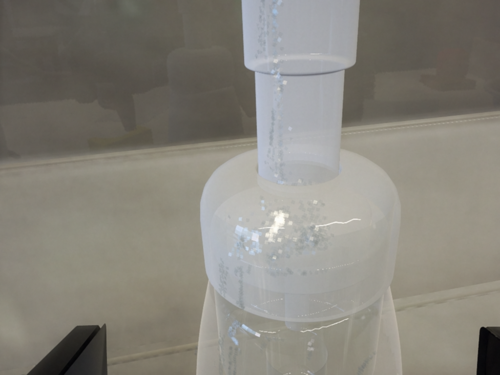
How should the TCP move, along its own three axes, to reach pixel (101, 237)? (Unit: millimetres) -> left 77, up 12 and forward 84
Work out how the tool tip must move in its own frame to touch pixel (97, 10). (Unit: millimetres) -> left 68, up 104 and forward 61
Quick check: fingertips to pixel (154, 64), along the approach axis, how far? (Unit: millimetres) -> 71
